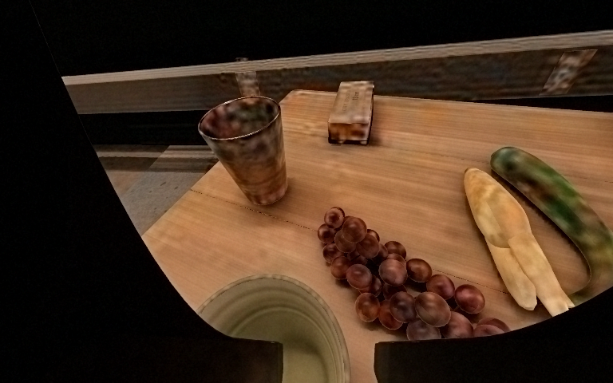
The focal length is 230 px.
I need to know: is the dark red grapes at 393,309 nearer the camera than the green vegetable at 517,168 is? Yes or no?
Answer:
yes
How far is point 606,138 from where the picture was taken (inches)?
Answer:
roughly 10.3 inches
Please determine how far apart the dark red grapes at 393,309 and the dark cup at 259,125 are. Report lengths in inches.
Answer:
roughly 8.2 inches
